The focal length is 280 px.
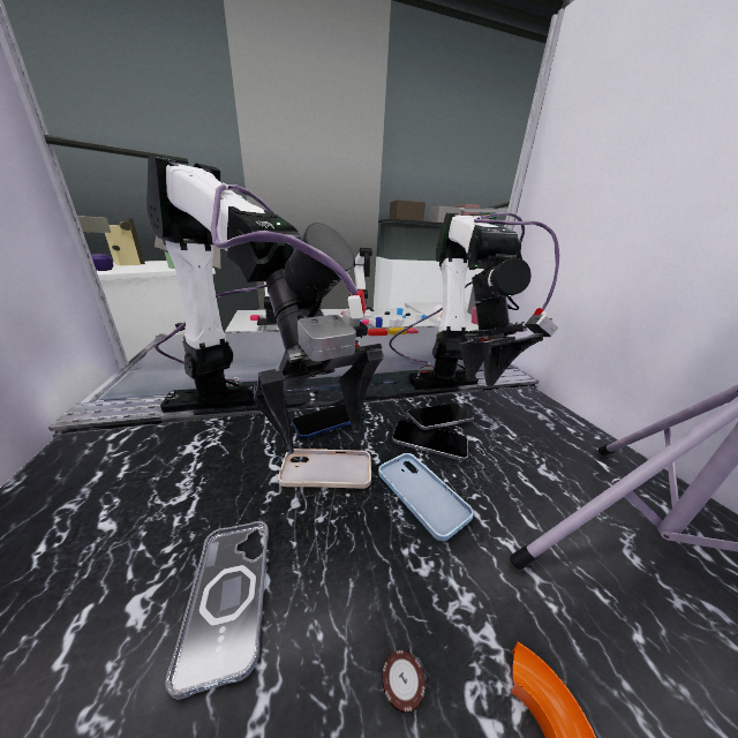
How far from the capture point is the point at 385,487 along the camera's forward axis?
0.459 meters

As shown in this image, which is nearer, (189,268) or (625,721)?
(625,721)

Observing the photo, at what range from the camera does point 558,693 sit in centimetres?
24.9

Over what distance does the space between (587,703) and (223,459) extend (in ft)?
1.758

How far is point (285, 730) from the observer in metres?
0.230

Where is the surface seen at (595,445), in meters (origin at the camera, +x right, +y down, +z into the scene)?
(0.473, 0.160, 0.583)

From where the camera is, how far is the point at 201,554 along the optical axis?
350mm

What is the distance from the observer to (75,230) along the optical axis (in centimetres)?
64.4

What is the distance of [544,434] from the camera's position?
0.610 m

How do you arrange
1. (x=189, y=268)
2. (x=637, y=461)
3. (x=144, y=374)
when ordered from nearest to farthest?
(x=189, y=268), (x=637, y=461), (x=144, y=374)

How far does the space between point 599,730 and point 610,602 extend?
127 millimetres

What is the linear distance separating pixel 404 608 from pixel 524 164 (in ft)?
3.678

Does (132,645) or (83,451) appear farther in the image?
(83,451)

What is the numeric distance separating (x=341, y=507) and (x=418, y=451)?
188 mm

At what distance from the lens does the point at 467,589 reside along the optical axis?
32.9cm

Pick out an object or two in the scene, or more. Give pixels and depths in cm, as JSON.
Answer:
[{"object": "cream phone case", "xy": [358, 468], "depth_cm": 48.7}, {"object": "black phone", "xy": [454, 413], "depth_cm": 64.4}, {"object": "blue phone case", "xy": [436, 513], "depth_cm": 41.5}, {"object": "small reddish white disc", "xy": [398, 678], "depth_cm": 25.7}, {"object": "clear phone case", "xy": [225, 645], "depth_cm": 27.2}]

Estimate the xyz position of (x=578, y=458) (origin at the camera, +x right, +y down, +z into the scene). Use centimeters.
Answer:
(40.9, 17.4, 54.5)

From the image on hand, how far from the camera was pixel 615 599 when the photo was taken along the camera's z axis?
328 millimetres
